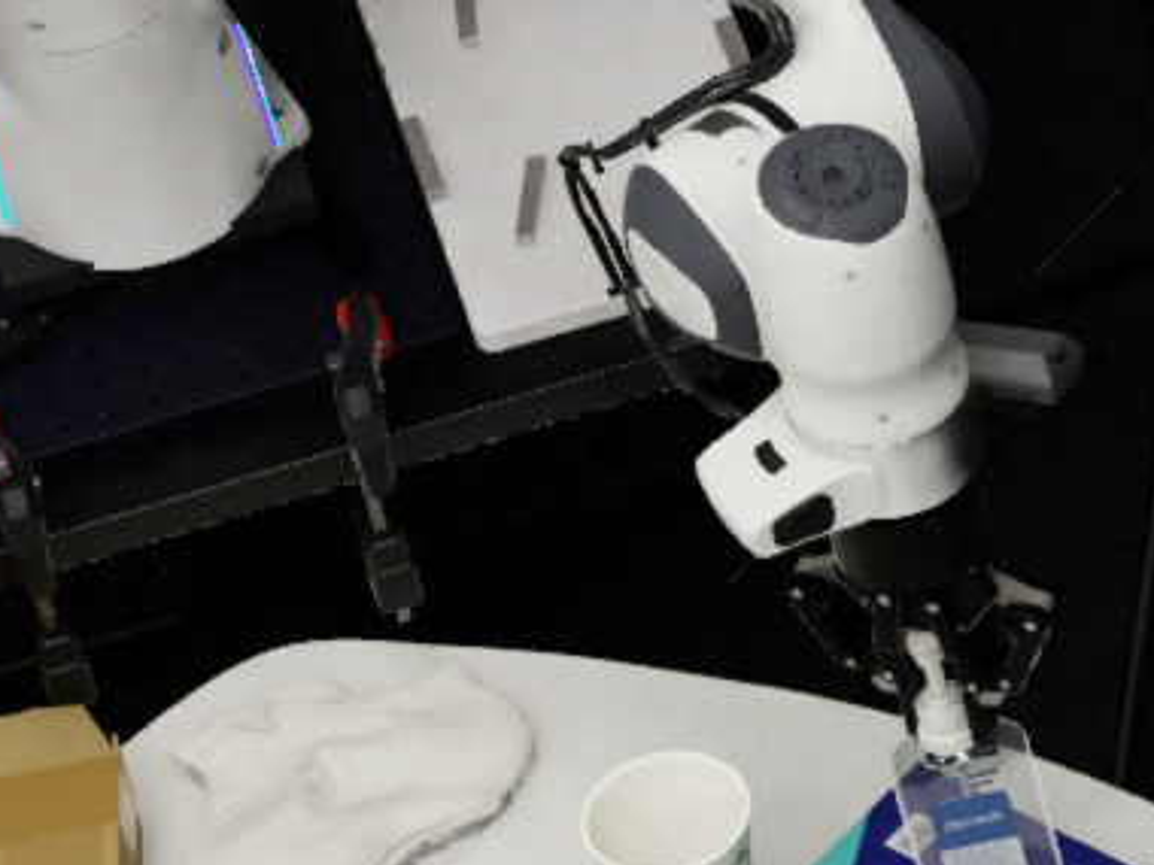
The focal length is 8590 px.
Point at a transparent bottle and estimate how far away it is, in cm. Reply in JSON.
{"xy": [997, 799], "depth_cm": 415.5}
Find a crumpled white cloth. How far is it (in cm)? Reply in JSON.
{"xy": [365, 799], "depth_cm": 447.3}
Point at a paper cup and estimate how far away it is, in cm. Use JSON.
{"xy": [663, 796], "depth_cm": 435.3}
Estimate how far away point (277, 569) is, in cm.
478.2
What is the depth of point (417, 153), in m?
4.592
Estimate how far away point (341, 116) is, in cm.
463.8
